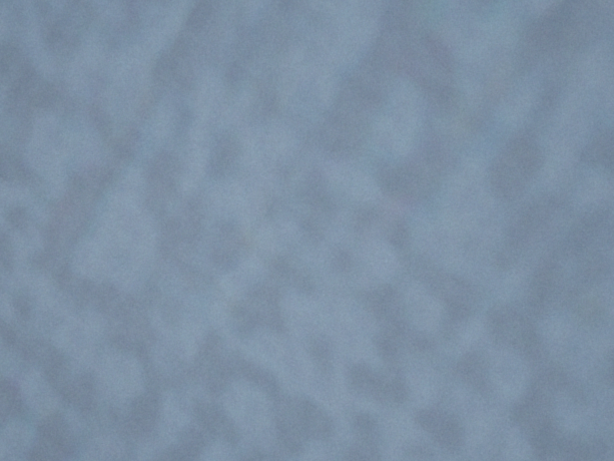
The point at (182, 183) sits twenty-five centimetres from the camera.
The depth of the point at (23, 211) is twenty-six centimetres.
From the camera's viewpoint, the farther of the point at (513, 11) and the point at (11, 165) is the point at (11, 165).
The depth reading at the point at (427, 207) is twenty-three centimetres.
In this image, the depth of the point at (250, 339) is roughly twenty-five centimetres.
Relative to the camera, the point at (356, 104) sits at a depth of twenty-three centimetres.
